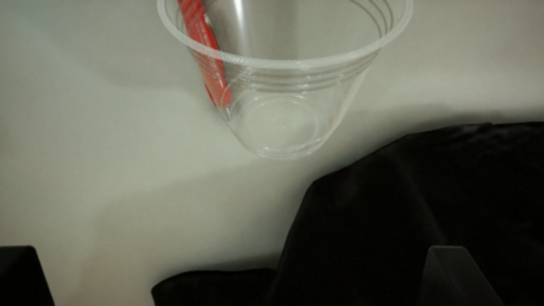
[request] What depth does the camera see point (152, 89) at? (Unit: cm) Digits only.
[reply] 21.8
[request] Point (110, 4) — depth? (Unit: cm) Digits only.
[reply] 19.2
[request] Tell me which of point (147, 266) and point (383, 59) sits nearer to the lens.
[reply] point (383, 59)
[request] How far off is point (59, 8) from whoever took this picture? (Unit: cm) Digits only.
[reply] 19.4
[request] i need the depth for point (507, 280)
(Unit: cm) Digits only.
[reply] 24.2
[request] So how far away from us is point (246, 172) in this picture? (Unit: cm) Digits only.
[reply] 24.9
[request] Calculate the distance from point (507, 280) to point (110, 4). (Unit: cm) Digits only.
[reply] 28.7
[request] Estimate the real-world distance between point (147, 266) and point (152, 89). (Unit: cm) Digits only.
[reply] 15.6
